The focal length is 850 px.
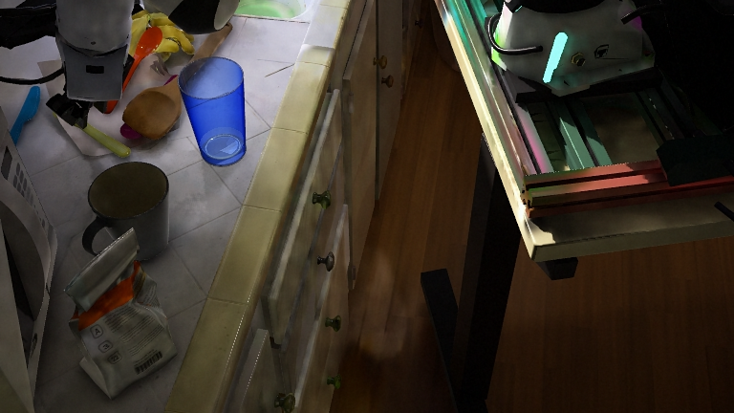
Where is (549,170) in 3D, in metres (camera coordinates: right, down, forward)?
(0.224, -0.044, 1.041)

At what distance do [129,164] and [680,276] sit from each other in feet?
5.25

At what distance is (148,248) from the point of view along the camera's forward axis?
1.06 meters

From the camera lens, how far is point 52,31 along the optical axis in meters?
1.04

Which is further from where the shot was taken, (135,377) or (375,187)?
(375,187)

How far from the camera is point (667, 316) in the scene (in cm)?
210.4

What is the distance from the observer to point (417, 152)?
2499 millimetres

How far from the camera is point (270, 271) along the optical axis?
3.949 feet

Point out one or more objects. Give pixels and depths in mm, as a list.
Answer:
- drinking glass (201, 85): 1163 mm
- wooden spoon (150, 121): 1227 mm
- gray mug (132, 195): 1083 mm
- white bag (104, 322): 889 mm
- cabinet door (362, 212): 2044 mm

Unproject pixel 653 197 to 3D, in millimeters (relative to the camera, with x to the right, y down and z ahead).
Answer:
(353, -11, 1046)

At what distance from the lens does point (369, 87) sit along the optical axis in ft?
6.08

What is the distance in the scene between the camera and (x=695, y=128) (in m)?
1.09

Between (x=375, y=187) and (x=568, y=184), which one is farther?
(x=375, y=187)

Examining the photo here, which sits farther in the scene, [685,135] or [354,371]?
[354,371]

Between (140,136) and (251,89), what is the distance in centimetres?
18.8

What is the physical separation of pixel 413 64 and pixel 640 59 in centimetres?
166.2

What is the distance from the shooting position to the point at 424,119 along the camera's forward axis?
259.7 cm

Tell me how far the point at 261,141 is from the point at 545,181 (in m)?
0.42
